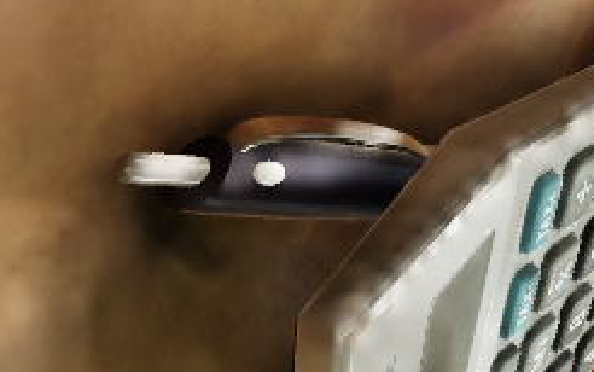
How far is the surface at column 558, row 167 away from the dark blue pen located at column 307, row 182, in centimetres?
The estimated distance from the dark blue pen located at column 307, row 182 to the surface at column 558, row 167 is 4.2 centimetres.
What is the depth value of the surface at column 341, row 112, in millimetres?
The camera is separated from the surface at column 341, row 112 by 152 millimetres.
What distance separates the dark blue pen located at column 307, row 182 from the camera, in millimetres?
Looking through the camera, the dark blue pen located at column 307, row 182 is about 132 millimetres away.
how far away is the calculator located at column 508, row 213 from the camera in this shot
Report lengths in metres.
Along the camera's viewing axis, the calculator located at column 508, row 213 is 0.135 metres out.
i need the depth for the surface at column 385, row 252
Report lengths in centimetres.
Along the camera's viewing axis, the surface at column 385, row 252 is 10.9 centimetres out.
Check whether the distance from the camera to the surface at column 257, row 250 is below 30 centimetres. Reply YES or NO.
YES
